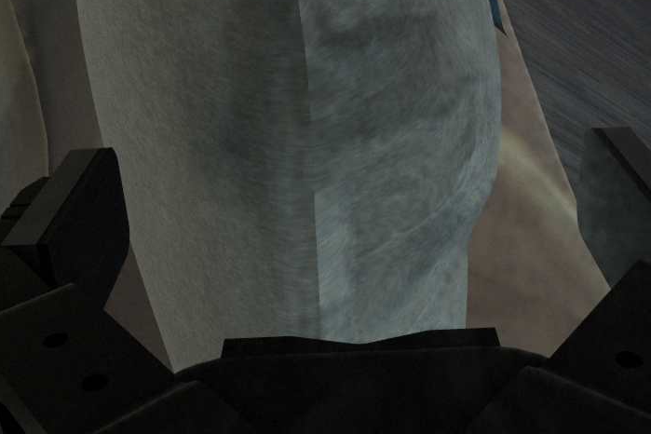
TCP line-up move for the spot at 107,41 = 5.3 cm left, then 1.6 cm up
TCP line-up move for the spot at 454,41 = 2.0 cm right, then 2.3 cm up
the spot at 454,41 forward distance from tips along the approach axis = 1.0 cm
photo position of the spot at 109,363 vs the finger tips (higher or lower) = lower
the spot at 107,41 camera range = 17.8 cm
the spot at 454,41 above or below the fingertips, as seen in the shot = above
